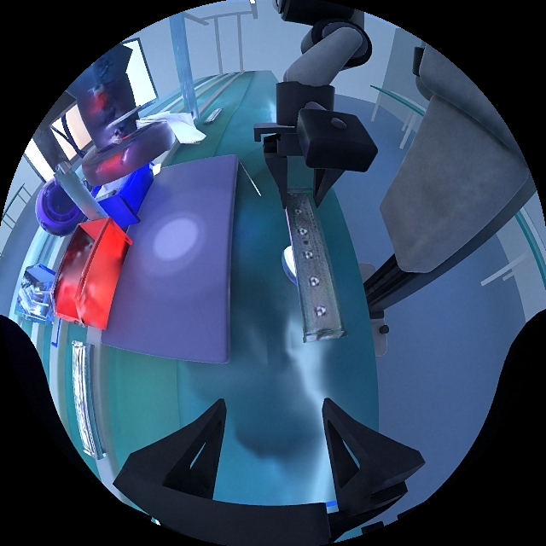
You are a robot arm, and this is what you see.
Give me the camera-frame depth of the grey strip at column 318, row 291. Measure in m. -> About 0.174 m.
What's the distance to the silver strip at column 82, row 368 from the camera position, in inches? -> About 5.8 in.
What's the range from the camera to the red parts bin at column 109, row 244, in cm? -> About 21.1 cm.
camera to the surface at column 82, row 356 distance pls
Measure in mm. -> About 156 mm.
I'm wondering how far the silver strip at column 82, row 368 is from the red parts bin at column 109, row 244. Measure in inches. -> About 7.6 in.
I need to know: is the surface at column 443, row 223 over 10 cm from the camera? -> Yes.
